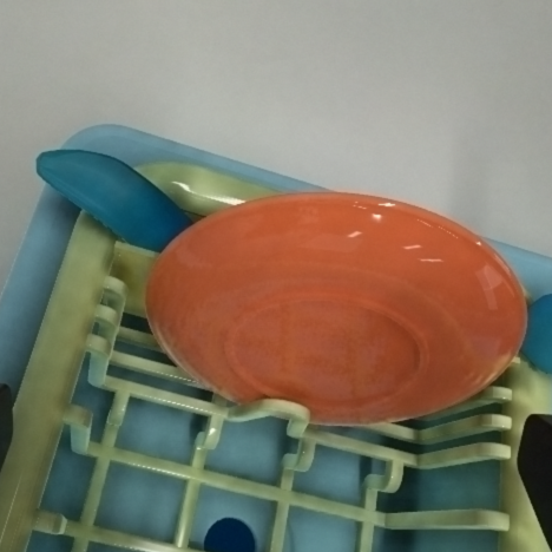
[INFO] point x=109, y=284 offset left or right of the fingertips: 3.8 centimeters to the left
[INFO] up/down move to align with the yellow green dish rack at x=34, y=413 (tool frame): 1.7 centimeters down
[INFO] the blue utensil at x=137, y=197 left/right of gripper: left
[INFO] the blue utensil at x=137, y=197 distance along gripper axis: 6.9 centimeters
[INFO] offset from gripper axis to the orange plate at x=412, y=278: 3.4 centimeters to the right / 1.4 centimeters up
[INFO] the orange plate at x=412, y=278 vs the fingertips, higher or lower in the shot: higher
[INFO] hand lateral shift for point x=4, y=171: 10.6 centimeters to the left
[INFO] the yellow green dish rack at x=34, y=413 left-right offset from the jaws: 5.1 centimeters to the left
